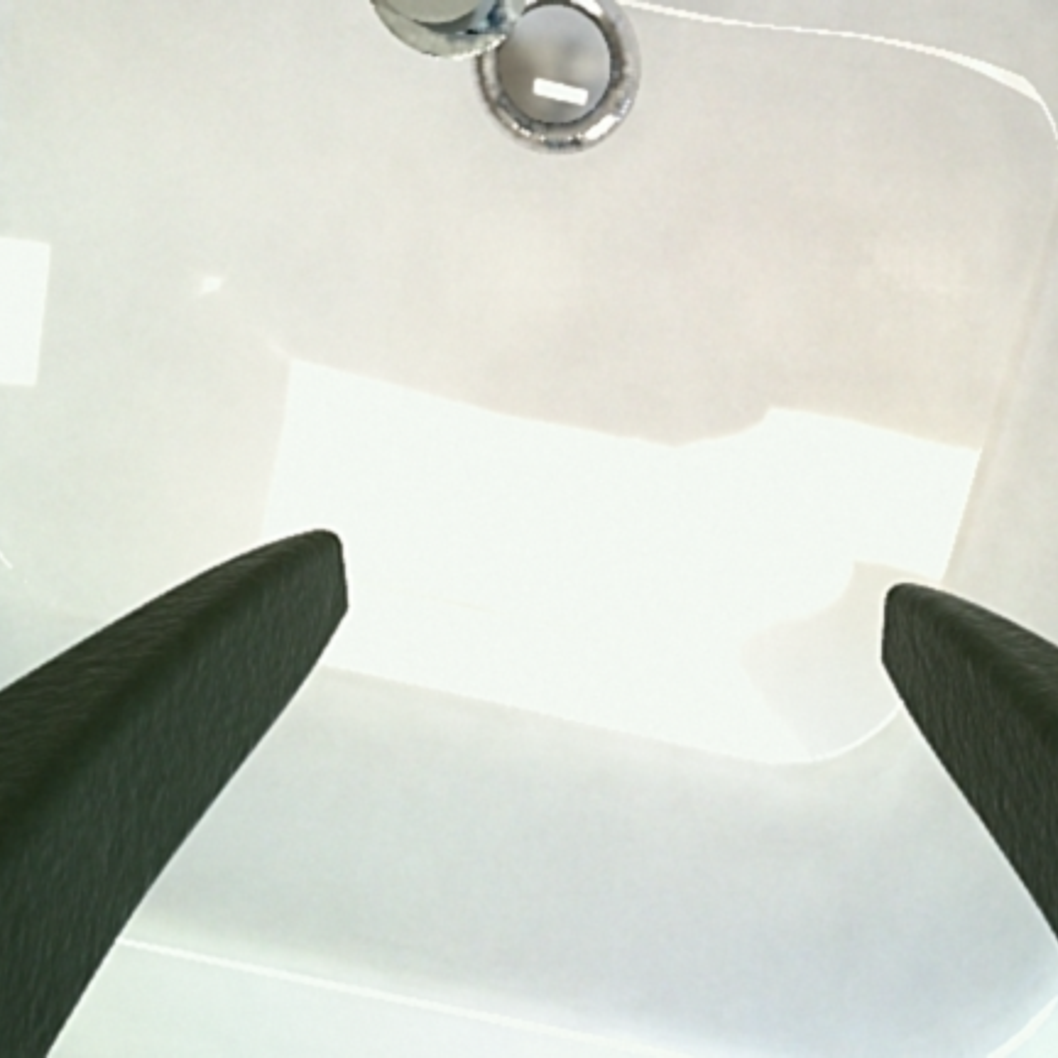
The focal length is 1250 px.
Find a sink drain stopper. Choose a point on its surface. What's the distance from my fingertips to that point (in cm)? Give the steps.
Where the fingertips would meet: at (632, 598), depth: about 16.2 cm
Sink drain stopper: at (552, 60), depth: about 40.7 cm
Forward = object depth - fingertip depth = 40.7 - 16.2 = 24.5 cm
Right of the fingertips: about -3.3 cm
Down from the fingertips: about -16.2 cm
Straight-line distance = sqrt(forward^2 + right^2 + down^2) = sqrt(24.5^2 + (-3.3)^2 + (-16.2)^2) = 29.6 cm
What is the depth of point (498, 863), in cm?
39.8
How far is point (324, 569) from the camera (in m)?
0.16
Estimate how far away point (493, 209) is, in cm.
42.4
